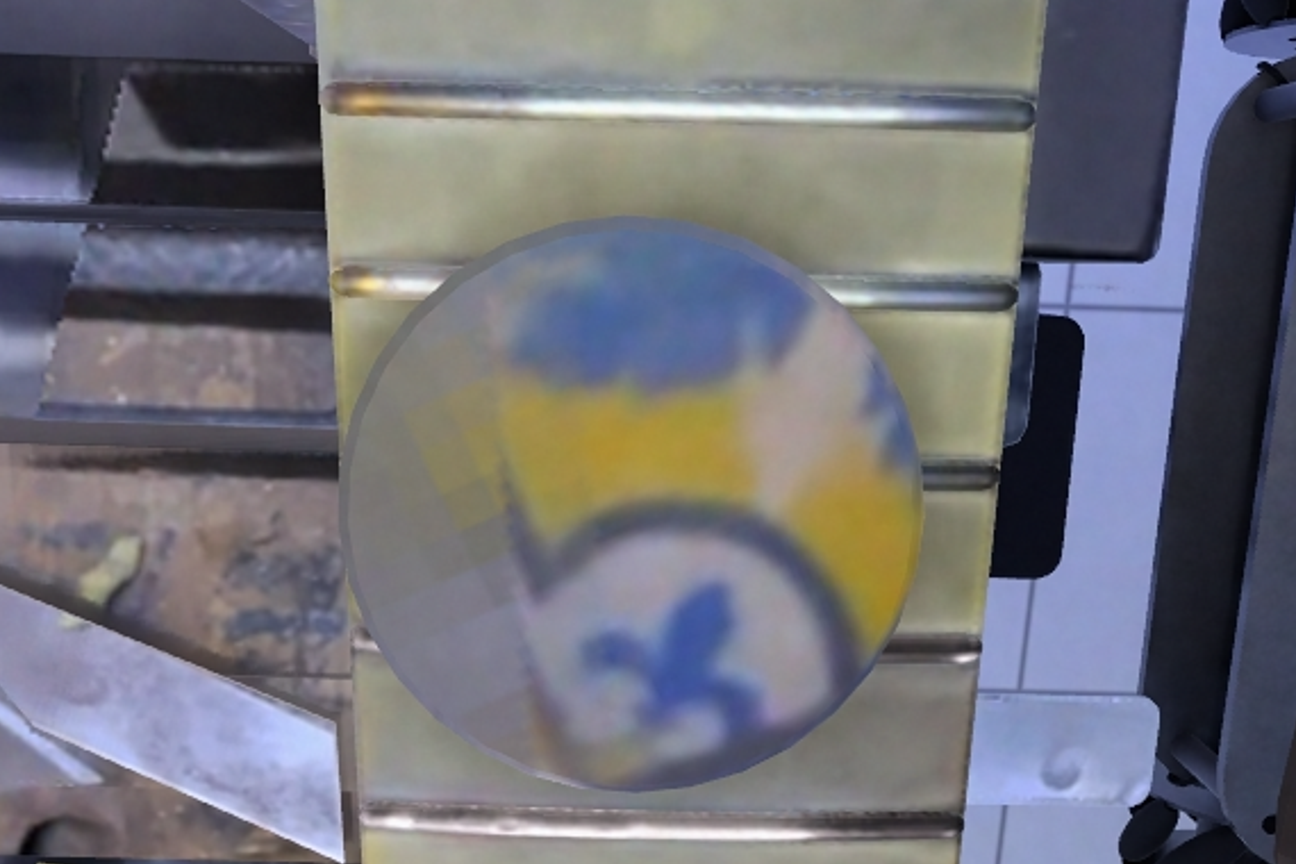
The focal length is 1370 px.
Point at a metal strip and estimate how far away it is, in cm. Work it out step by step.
Pixel: (1028, 758)
Edge pixels: (1061, 804), (1064, 693)
Size in pixels = sqrt((1064 - 1061)^2 + (804 - 693)^2) = 111 px
Actual size ≈ 1.5 cm
Distance = focal length * actual size / size in pixels = 1370 * 1.5 / 111 = 18.5 cm
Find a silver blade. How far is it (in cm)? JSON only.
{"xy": [135, 692], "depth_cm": 17.4}
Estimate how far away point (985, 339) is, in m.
0.112
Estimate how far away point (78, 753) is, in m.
0.179
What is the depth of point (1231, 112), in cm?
85.0
